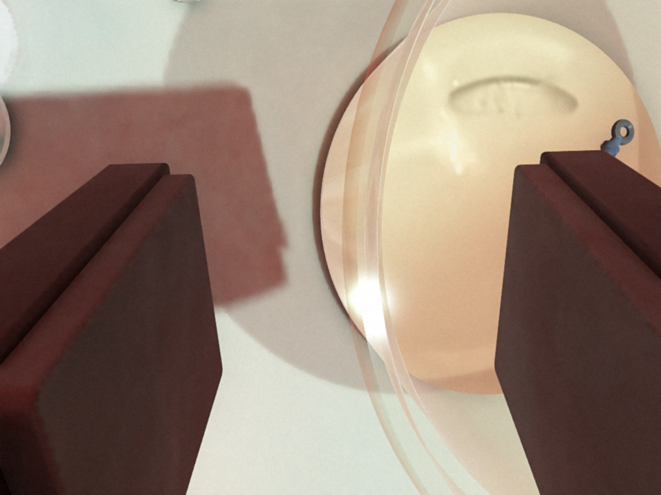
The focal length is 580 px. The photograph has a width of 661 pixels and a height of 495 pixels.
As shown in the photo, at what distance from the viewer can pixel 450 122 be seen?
0.144 meters

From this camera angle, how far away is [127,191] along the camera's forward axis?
0.055m

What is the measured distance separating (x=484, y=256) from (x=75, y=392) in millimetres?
127

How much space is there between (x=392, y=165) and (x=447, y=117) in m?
0.018

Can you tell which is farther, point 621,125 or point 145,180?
point 621,125

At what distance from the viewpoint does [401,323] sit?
0.479 ft

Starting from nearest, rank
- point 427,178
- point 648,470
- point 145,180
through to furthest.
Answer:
point 648,470
point 145,180
point 427,178

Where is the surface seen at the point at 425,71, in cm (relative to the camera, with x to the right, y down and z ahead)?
(2.3, -4.3, 14.1)

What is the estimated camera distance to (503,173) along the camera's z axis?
0.489ft

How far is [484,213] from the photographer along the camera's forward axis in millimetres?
149

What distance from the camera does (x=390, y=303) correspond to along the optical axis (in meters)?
0.145

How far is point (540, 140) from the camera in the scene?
0.151 meters

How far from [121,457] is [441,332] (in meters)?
0.116

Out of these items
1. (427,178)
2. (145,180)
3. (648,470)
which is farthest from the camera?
(427,178)

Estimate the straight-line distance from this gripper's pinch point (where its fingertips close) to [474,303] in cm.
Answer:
9.0

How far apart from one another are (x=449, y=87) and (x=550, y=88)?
2.8 cm

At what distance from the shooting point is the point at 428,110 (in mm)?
142

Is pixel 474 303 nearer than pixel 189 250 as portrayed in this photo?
No

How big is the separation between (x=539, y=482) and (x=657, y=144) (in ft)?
0.442

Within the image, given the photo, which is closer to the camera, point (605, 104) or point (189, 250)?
point (189, 250)

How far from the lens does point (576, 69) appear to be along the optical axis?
0.151m

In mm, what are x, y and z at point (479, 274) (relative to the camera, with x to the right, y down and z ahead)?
(38, 7, 150)

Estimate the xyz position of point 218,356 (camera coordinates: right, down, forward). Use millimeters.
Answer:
(-14, 13, 72)

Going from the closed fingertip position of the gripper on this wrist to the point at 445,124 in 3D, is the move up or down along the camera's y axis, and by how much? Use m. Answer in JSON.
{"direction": "up", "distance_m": 0.034}

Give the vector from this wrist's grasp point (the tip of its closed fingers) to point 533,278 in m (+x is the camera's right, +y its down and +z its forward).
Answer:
(0.016, 0.000, -0.012)

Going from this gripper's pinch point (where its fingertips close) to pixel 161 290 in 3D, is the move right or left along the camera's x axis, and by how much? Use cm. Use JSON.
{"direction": "left", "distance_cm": 1.8}

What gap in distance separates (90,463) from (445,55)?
129 mm
